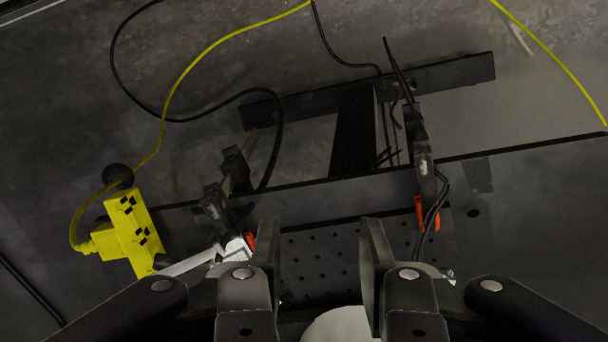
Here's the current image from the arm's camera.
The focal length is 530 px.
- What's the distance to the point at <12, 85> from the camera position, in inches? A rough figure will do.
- 57in
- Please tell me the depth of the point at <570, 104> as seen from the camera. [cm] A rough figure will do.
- 130cm
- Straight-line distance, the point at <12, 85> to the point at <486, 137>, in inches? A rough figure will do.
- 50in
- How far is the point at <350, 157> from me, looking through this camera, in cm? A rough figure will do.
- 85cm
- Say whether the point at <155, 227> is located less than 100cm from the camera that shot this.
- Yes
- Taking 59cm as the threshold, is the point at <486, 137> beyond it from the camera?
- Yes
